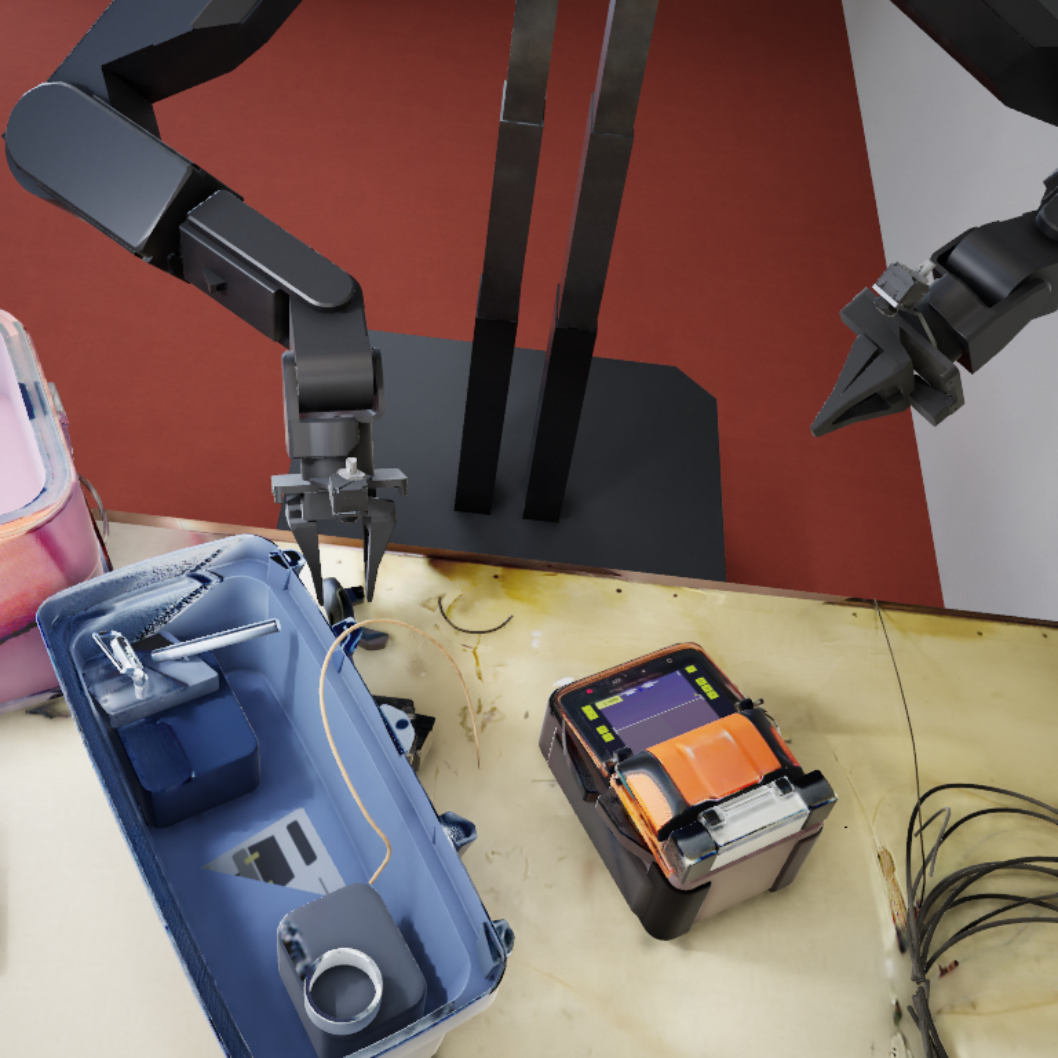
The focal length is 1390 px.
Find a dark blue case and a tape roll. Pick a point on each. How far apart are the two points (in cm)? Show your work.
Dark blue case: pixel (183, 759), depth ≈ 98.6 cm
Tape roll: pixel (345, 1028), depth ≈ 86.0 cm
Offset in the image plane ≈ 19.5 cm
Depth offset = 98.6 - 86.0 = 12.6 cm
Total distance = sqrt(offset in the image plane^2 + depth offset^2) = sqrt(19.5^2 + 12.6^2) = 23.2 cm
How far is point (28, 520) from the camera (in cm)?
94.0
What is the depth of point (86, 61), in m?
1.13
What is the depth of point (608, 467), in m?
1.98
